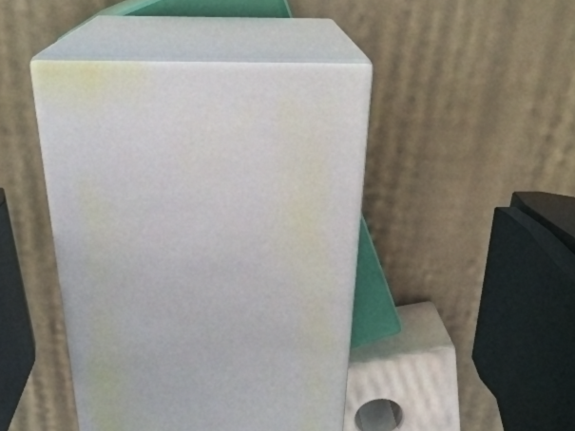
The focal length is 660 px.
Distance from the natural wooden arch block at x=204, y=192 to pixel x=479, y=157, in mm?
I'd say 79 mm.
Guess how far the natural wooden arch block at x=204, y=192 is from the lens. Use mm.
The depth is 62 mm.
From the camera's point of view, is pixel x=199, y=202 or pixel x=479, y=157 farther away?
Pixel x=479, y=157, it's more distant.
Give me the depth of pixel x=245, y=282. Use mm.
That's 66 mm.
What depth would a depth sensor at the camera report for pixel x=81, y=248, in mm?
Depth: 64 mm.
From the camera's point of view, is pixel x=143, y=286 more than 50 mm away? Reply YES or NO.
YES
What's the length of the vector from pixel x=245, y=282 to pixel x=81, y=248, in mm?
17 mm
